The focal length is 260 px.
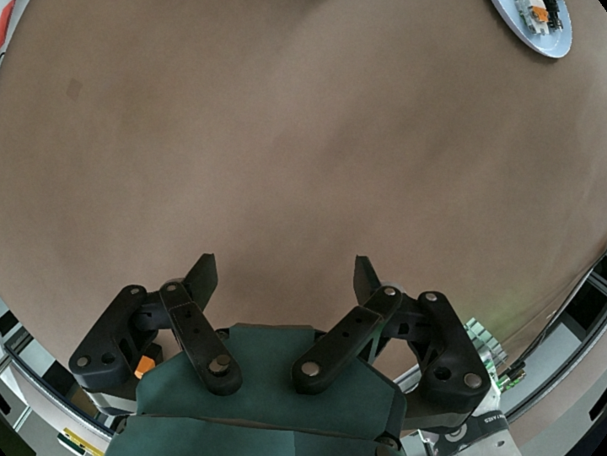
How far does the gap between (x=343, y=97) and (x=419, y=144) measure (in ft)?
0.299

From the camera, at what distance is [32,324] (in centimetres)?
36.2

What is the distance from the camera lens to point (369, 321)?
0.272 ft

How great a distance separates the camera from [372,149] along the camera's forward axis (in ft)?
0.788

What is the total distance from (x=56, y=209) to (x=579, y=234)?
0.879m

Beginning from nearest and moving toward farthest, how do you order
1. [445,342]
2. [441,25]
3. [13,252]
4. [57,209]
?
[445,342] → [441,25] → [57,209] → [13,252]

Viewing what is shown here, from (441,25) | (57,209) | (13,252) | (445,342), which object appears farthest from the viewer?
(13,252)

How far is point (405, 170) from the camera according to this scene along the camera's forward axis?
0.810ft

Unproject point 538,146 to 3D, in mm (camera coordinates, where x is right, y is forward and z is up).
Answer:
(315, 230, 106)

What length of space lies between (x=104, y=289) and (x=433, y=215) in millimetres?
465

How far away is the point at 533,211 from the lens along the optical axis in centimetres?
26.2

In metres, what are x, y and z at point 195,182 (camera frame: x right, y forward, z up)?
(-0.113, 0.250, 0.047)

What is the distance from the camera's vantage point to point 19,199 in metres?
0.249

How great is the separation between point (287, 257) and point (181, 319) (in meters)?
0.203

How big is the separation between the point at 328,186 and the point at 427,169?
0.109 metres

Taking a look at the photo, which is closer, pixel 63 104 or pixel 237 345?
pixel 237 345

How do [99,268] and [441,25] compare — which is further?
[99,268]

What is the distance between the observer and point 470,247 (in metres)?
0.279

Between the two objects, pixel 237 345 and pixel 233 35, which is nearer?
pixel 237 345

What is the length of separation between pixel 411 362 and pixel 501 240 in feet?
0.759

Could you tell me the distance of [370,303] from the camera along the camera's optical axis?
9.8cm

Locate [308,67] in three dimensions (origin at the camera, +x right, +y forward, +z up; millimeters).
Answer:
(6, 211, 152)

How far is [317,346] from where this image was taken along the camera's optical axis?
72 mm
